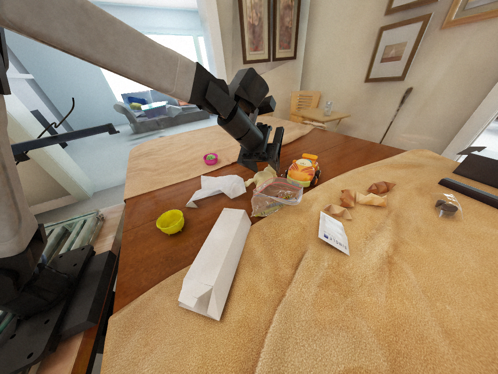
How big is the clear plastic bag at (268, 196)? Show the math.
Physical span ≈ 13.4 cm
Opposite edges: (251, 204), (300, 184)
Apparent span = √((300 − 251)² + (204 − 184)²) = 53 px
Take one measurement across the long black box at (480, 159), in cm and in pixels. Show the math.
Physical span ≈ 10.0 cm
Opposite edges: (473, 180), (485, 146)
Apparent span = √((485 − 473)² + (180 − 146)²) = 36 px
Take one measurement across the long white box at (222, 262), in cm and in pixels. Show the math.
Physical span ≈ 7.4 cm
Opposite edges: (197, 254), (236, 267)
Apparent span = √((236 − 197)² + (267 − 254)²) = 41 px
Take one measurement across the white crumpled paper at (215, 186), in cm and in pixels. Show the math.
Physical span ≈ 16.0 cm
Opposite edges: (194, 193), (243, 179)
Apparent span = √((243 − 194)² + (193 − 179)²) = 51 px
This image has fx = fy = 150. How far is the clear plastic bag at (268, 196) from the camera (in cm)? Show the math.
Depth = focal length × physical span / apparent span = 150 × 13.4 / 53 = 37.9 cm
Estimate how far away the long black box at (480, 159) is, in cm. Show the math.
Depth = focal length × physical span / apparent span = 150 × 10.0 / 36 = 41.7 cm
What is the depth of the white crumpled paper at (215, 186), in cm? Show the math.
Depth = focal length × physical span / apparent span = 150 × 16.0 / 51 = 47.1 cm
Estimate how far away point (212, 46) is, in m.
1.59
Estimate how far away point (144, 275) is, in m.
0.28
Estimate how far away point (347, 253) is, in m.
0.28
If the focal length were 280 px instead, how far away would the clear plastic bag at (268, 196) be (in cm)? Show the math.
Depth = focal length × physical span / apparent span = 280 × 13.4 / 53 = 70.8 cm
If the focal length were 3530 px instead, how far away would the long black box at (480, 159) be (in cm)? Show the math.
Depth = focal length × physical span / apparent span = 3530 × 10.0 / 36 = 980.6 cm
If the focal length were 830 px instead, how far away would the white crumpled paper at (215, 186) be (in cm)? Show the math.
Depth = focal length × physical span / apparent span = 830 × 16.0 / 51 = 260.4 cm
